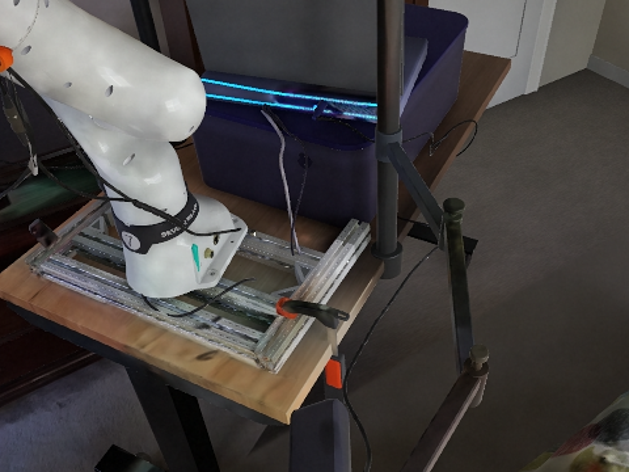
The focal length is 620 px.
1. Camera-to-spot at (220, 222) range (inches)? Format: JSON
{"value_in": 41.8}
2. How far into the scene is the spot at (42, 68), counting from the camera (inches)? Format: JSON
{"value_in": 26.9}
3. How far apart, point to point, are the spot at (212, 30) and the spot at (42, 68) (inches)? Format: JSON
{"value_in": 18.6}
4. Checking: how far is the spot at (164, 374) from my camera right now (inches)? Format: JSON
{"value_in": 40.6}
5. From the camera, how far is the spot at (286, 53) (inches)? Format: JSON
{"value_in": 42.9}
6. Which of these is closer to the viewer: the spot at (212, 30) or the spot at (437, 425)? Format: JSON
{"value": "spot at (437, 425)"}
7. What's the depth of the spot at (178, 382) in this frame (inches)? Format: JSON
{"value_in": 40.3}
